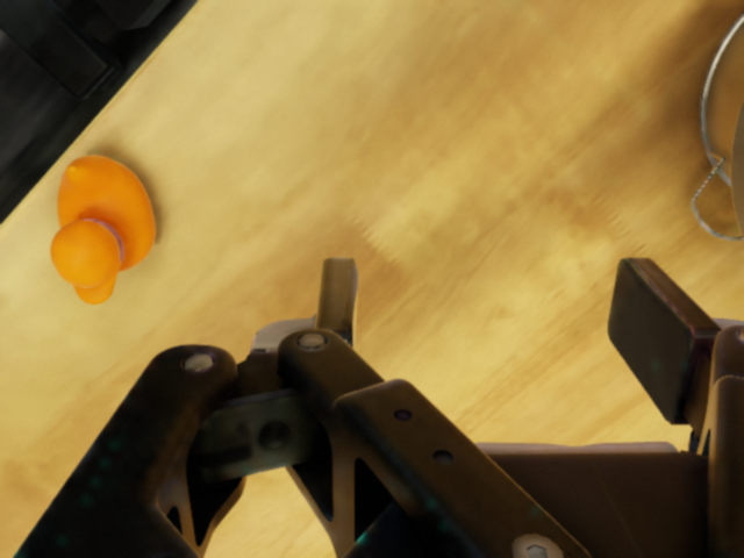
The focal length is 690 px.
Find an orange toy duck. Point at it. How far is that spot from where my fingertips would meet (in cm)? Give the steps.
Where the fingertips would meet: pixel (480, 284), depth ≈ 17.1 cm
Orange toy duck: pixel (88, 193), depth ≈ 26.0 cm
Forward = object depth - fingertip depth = 26.0 - 17.1 = 8.9 cm
Right of the fingertips ≈ -13.3 cm
Down from the fingertips ≈ -3.3 cm
Distance = √(forward² + right² + down²) = √(8.9² + (-13.3)² + (-3.3)²) = 16.3 cm
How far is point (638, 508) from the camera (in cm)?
8.7
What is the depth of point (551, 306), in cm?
31.2
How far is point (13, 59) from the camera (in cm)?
95.8
